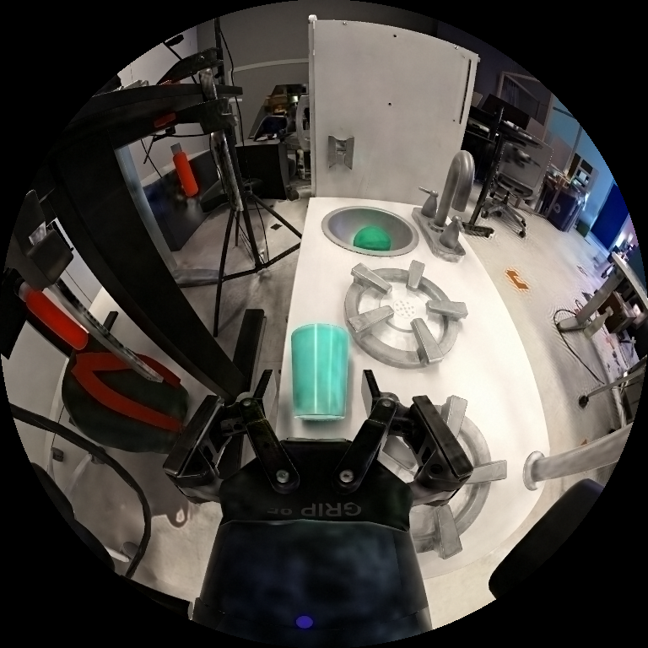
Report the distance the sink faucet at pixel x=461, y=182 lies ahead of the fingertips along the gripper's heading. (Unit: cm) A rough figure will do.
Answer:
9
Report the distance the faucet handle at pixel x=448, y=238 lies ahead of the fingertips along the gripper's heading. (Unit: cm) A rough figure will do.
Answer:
16
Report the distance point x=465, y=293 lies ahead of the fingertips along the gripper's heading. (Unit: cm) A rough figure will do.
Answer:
11
